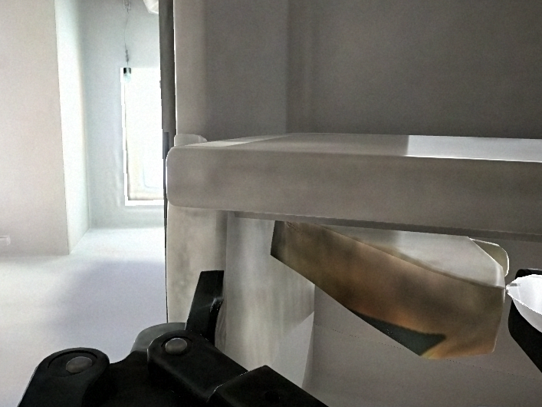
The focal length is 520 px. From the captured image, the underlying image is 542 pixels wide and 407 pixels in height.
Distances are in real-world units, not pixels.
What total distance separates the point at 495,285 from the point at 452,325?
0.050 ft

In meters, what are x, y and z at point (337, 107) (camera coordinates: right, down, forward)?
(0.036, -0.052, 0.283)

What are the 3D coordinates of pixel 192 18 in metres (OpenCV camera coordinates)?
(-0.031, -0.073, 0.208)

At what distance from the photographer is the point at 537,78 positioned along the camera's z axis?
24.8 cm

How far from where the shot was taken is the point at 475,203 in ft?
0.491

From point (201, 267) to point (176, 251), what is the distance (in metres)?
0.011

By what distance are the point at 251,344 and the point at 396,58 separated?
0.160m

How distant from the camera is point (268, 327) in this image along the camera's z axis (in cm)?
23.7

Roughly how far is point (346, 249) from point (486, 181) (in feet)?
0.157

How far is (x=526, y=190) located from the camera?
0.145 m

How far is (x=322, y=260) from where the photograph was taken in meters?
0.185

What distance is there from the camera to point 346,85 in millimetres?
280

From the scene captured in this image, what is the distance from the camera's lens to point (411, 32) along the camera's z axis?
264mm

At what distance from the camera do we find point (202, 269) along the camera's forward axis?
0.186 meters

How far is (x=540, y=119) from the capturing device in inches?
9.85

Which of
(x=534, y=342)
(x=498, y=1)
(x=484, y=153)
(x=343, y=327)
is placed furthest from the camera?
(x=343, y=327)

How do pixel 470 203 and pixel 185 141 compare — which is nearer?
pixel 470 203

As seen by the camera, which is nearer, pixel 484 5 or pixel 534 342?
pixel 534 342

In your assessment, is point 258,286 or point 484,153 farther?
point 258,286

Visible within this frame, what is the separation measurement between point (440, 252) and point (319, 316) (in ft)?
0.556

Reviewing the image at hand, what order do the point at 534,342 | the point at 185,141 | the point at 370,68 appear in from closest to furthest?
the point at 534,342 < the point at 185,141 < the point at 370,68

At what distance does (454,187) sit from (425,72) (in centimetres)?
13.2

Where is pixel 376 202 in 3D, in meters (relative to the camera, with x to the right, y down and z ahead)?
(0.032, 0.000, 0.159)
